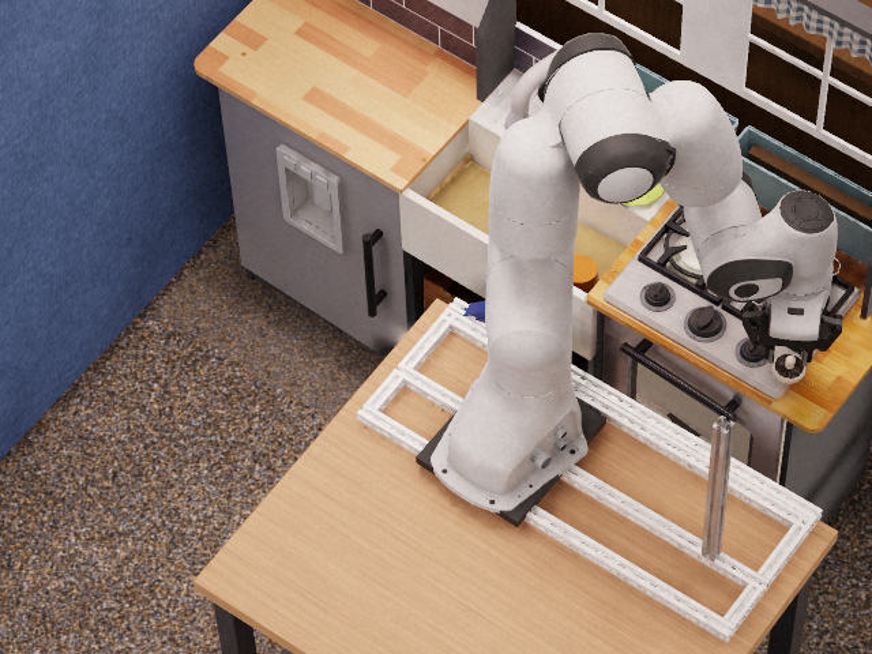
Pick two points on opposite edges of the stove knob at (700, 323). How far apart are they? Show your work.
Real size ≈ 4.8 cm
Edges: (688, 328), (720, 317)
Apparent size = √((720 - 688)² + (328 - 317)²) = 34 px
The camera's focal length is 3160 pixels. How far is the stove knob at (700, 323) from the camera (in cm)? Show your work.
Distance from the camera = focal length · real size / apparent size = 3160 · 4.8 / 34 = 446.1 cm
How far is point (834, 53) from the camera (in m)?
4.37
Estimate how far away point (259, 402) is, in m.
4.97
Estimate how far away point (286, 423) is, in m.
4.95
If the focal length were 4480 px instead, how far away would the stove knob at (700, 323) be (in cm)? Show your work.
Distance from the camera = focal length · real size / apparent size = 4480 · 4.8 / 34 = 632.5 cm
